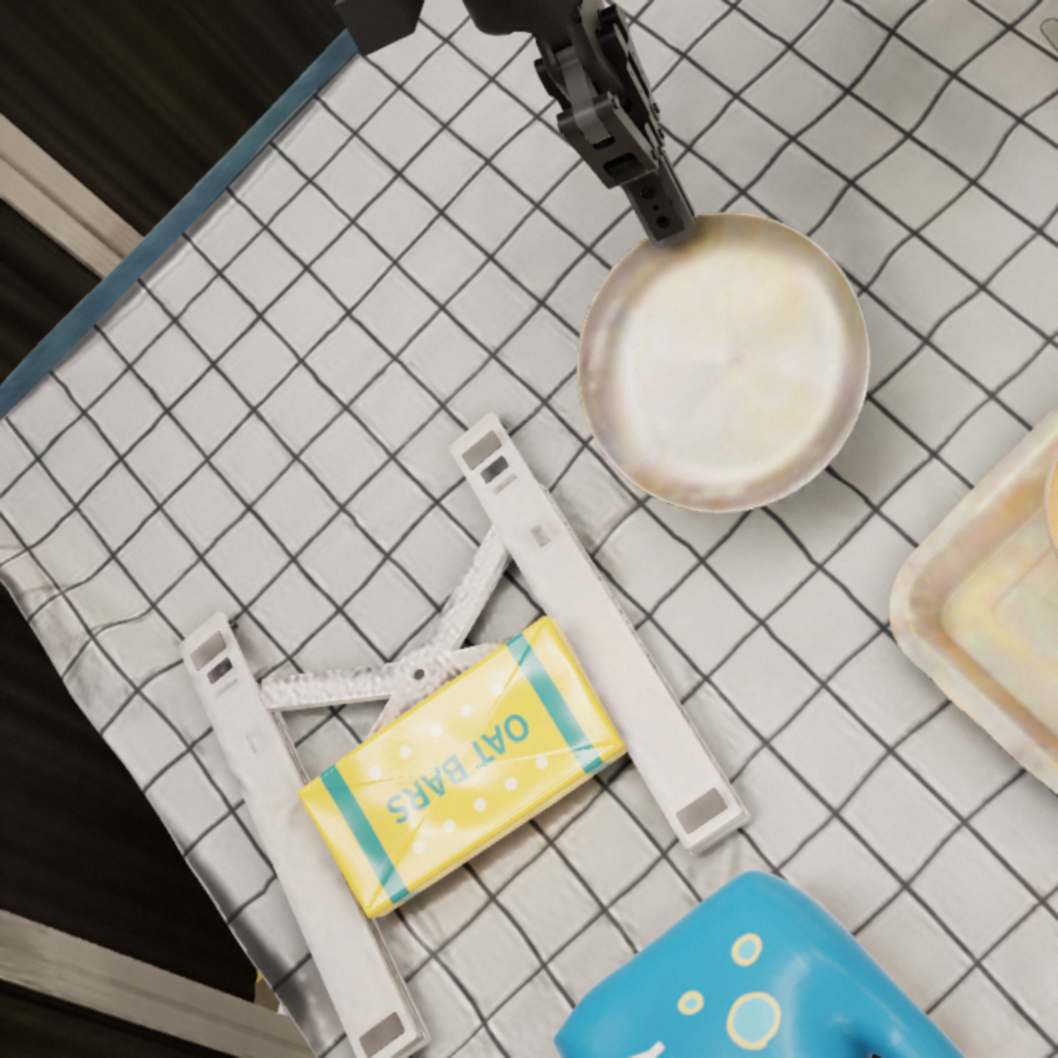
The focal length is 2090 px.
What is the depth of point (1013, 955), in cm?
87.7
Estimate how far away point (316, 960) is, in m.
1.008
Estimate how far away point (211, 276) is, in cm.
123.7
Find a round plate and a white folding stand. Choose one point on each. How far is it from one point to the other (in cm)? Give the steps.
Round plate: at (729, 371), depth ~ 97.3 cm
White folding stand: at (531, 509), depth ~ 105.4 cm
Offset across the image ~ 11.2 cm
Depth offset = 105.4 - 97.3 = 8.1 cm
Straight-line distance = sqrt(offset across the image**2 + depth offset**2) = sqrt(11.2**2 + 8.1**2) = 13.8 cm
